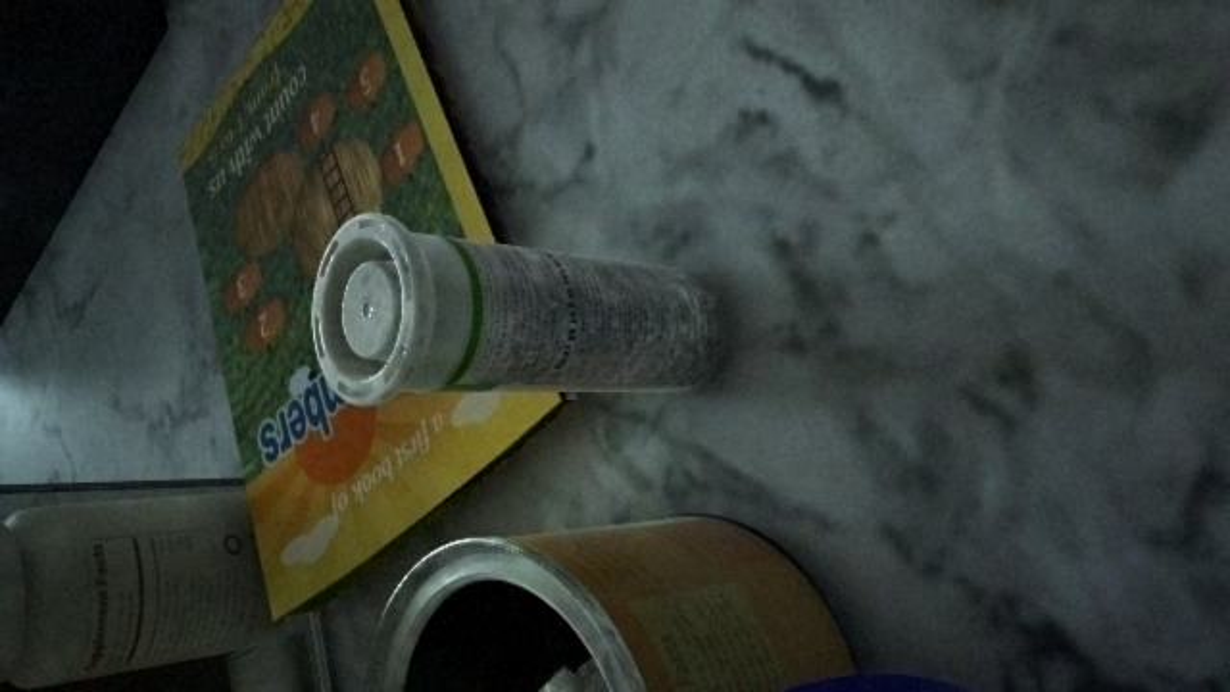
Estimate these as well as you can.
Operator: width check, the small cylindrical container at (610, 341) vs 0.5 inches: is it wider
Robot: Yes
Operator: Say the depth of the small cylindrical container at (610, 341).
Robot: 8.5 inches
